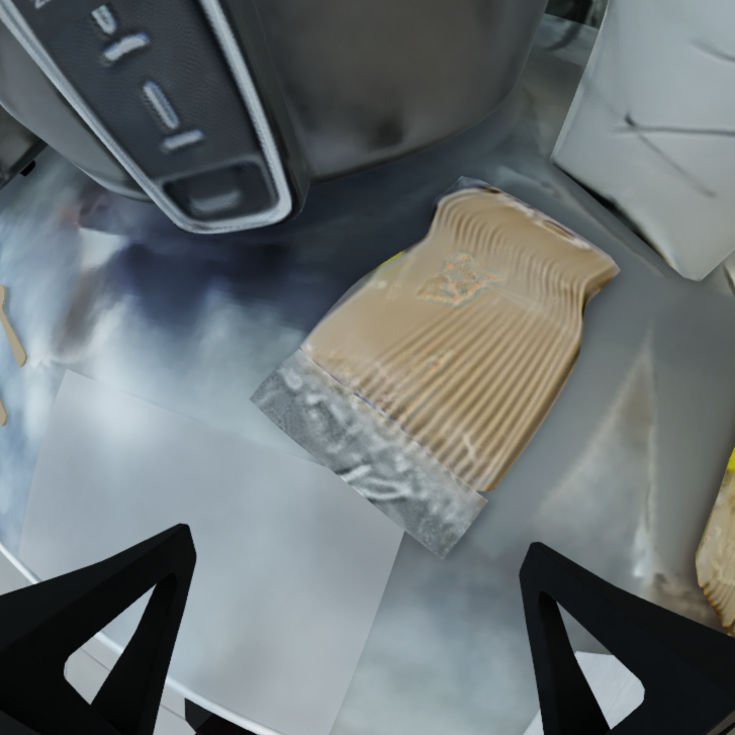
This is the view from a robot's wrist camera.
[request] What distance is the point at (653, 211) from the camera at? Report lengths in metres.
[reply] 0.169 metres
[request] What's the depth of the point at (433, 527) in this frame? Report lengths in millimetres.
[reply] 156 millimetres
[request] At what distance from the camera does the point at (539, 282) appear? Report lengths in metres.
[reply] 0.179 metres
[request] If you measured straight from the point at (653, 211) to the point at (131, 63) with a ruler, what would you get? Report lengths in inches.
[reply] 9.8 inches
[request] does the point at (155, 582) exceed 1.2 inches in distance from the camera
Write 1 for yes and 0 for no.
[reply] 1
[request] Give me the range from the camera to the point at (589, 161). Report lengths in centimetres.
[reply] 18.7 centimetres
